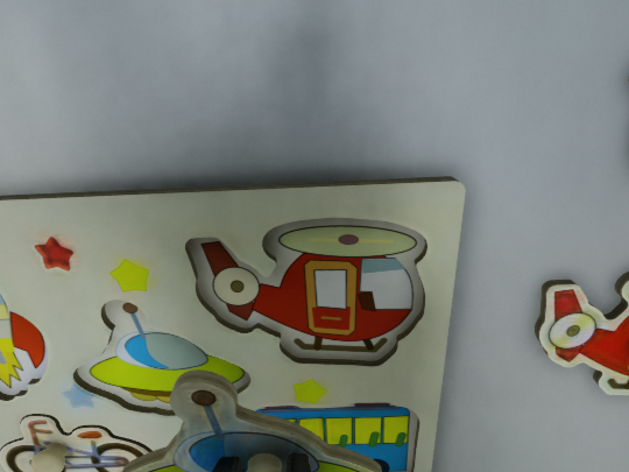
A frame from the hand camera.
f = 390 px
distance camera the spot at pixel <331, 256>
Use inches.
5.3 in
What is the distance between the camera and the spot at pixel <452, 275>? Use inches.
5.3 in
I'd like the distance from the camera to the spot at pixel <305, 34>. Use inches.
4.4 in
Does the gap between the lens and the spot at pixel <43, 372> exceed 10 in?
no
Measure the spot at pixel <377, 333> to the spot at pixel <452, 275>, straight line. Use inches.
1.4 in
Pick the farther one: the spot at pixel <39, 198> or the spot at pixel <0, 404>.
the spot at pixel <0, 404>
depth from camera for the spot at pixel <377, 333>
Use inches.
5.9 in
